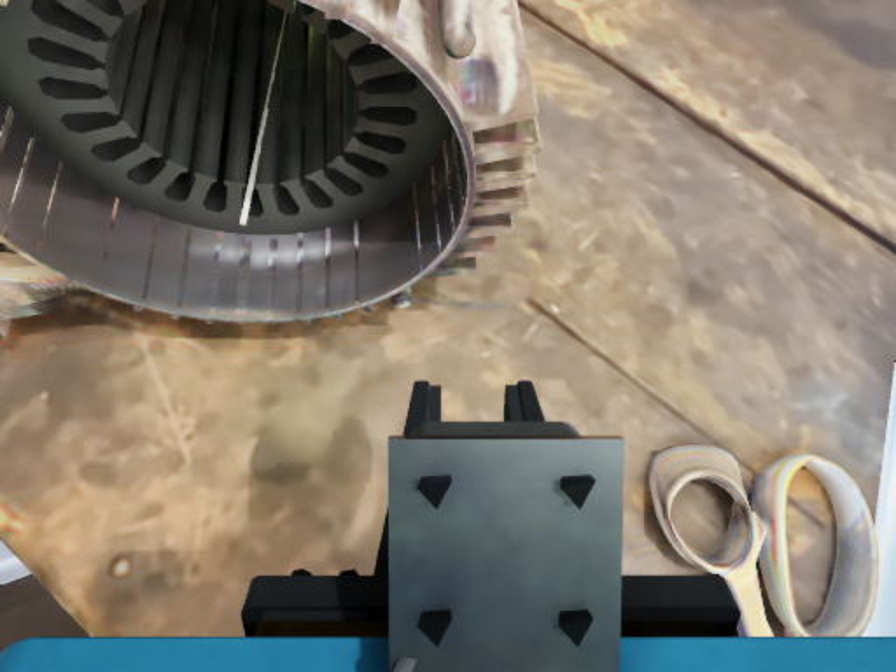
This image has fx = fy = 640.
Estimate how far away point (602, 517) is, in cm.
7.4
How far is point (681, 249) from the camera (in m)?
0.29
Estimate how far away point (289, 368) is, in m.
0.26
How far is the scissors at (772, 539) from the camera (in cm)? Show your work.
Physical size ~ 7.7 cm
Edge pixels: (668, 539), (876, 539)
Apparent size = 876 - 668 = 208 px
Distance from the camera = focal length * physical size / apparent size = 640 * 7.7 / 208 = 23.7 cm
